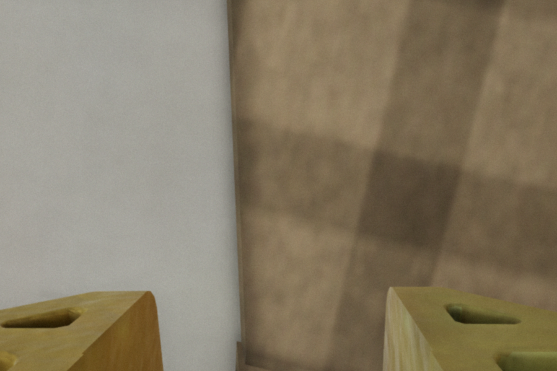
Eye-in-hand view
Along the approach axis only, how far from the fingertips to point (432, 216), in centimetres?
Approximately 5.0 centimetres

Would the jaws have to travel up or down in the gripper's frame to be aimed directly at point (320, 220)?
Down

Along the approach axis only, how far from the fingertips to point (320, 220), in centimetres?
Approximately 5.2 centimetres

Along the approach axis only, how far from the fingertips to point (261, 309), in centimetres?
Approximately 4.8 centimetres

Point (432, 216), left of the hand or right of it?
Right

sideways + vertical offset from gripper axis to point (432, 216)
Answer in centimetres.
Right 2.4 centimetres, then down 1.4 centimetres

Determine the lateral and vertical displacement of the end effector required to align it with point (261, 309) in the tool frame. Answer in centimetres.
Left 0.4 centimetres, then down 3.1 centimetres

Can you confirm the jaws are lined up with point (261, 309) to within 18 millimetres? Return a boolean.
False

